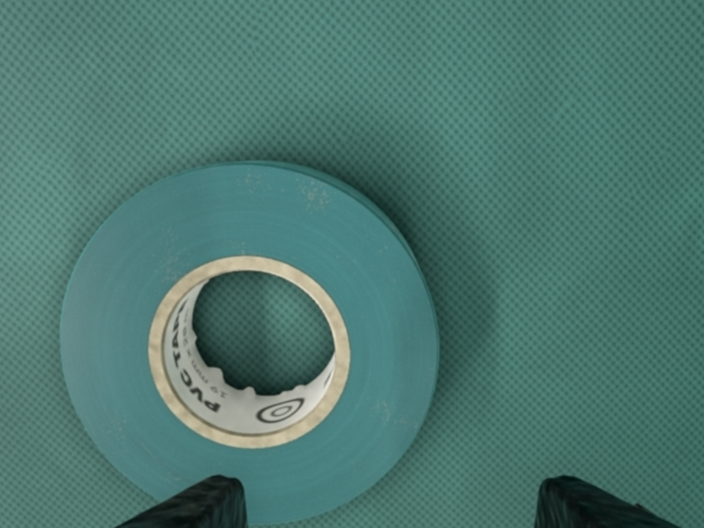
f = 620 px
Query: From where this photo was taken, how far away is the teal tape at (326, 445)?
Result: 11.8 cm
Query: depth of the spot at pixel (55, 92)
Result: 12.7 cm
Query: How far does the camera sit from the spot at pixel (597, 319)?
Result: 13.3 cm
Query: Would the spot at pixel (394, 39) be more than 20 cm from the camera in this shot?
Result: no
